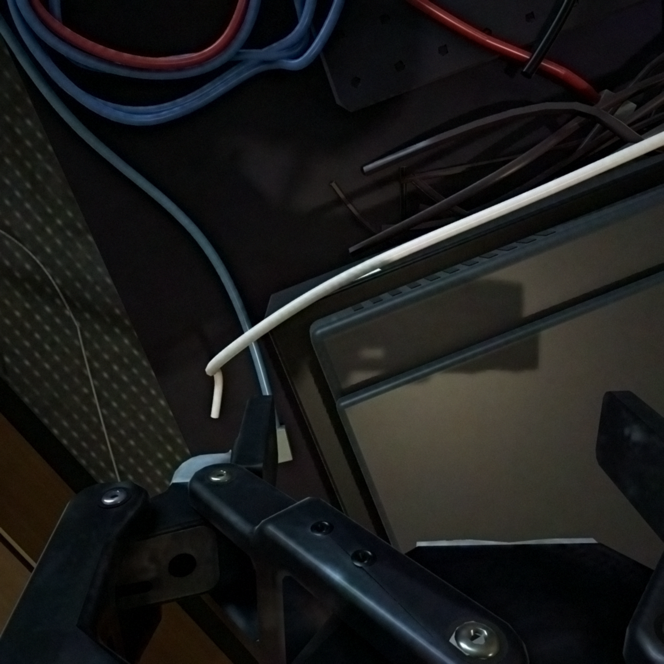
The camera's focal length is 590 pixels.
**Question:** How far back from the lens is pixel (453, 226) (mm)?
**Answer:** 239 millimetres.

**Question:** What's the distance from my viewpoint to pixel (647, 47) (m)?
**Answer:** 0.340 metres.

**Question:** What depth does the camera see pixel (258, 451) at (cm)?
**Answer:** 12.5 centimetres.

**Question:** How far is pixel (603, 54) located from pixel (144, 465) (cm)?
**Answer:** 100.1 centimetres.

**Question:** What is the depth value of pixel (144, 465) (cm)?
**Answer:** 109.9 centimetres.

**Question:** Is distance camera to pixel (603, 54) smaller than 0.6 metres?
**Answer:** Yes.

